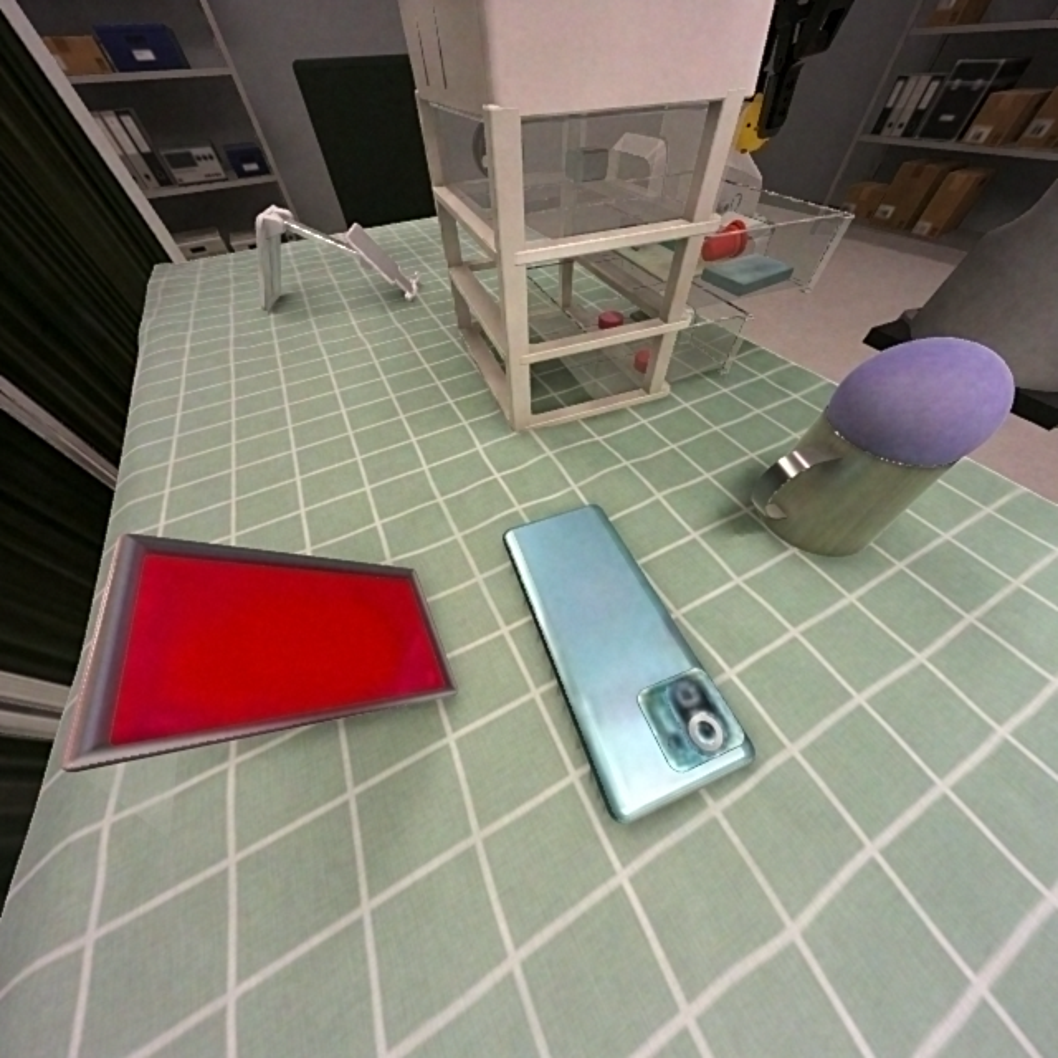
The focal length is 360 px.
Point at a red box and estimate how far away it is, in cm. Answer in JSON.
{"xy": [222, 640], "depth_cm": 13.2}
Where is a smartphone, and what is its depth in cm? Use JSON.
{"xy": [653, 741], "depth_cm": 16.3}
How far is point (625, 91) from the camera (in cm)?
17.7
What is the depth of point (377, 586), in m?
0.201
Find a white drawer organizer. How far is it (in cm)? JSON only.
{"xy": [564, 83], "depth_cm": 16.8}
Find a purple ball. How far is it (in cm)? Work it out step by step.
Position in the image: (888, 405)
Endpoints: (920, 339), (920, 465)
Span in pixels = 465 - 339 = 126 px
Real span: about 5.8 cm
Distance from the camera = focal length * real span / span in pixels = 360 * 5.8 / 126 = 16.6 cm
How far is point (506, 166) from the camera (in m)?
0.182
